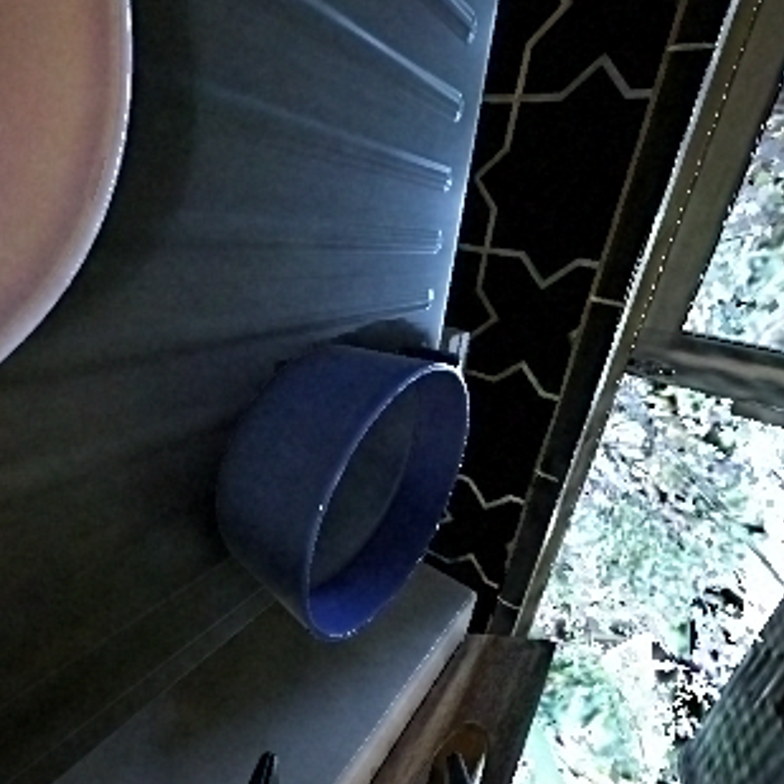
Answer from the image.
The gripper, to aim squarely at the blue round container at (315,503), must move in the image up.
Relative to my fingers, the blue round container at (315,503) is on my left.
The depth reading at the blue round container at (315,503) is 115 mm.
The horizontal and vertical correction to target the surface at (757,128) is 269 mm right and 219 mm up.
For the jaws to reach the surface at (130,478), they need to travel 67 mm left, 48 mm up and 44 mm forward.
